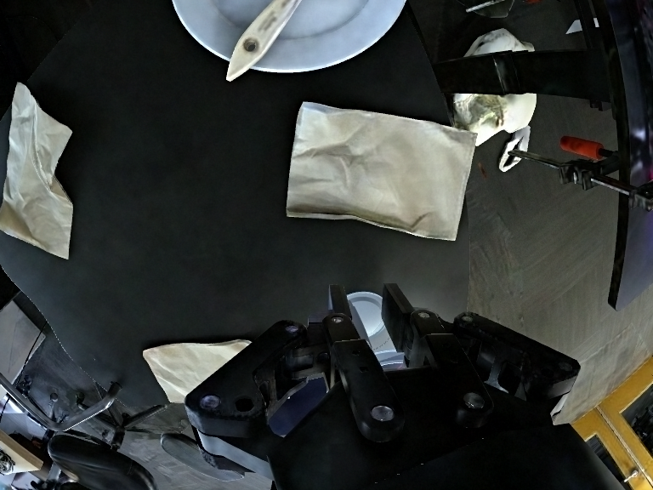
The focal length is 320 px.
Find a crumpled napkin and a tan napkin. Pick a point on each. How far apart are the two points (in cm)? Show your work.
Crumpled napkin: at (48, 220), depth ≈ 24.3 cm
Tan napkin: at (394, 156), depth ≈ 26.3 cm
Gap across the image ≈ 34.6 cm
Depth gap = 26.3 - 24.3 = 2.0 cm
Straight-line distance = sqrt(gap across the image^2 + depth gap^2) = sqrt(34.6^2 + 2.0^2) = 34.7 cm
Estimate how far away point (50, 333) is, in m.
1.128
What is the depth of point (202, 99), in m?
0.227
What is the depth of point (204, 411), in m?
0.074
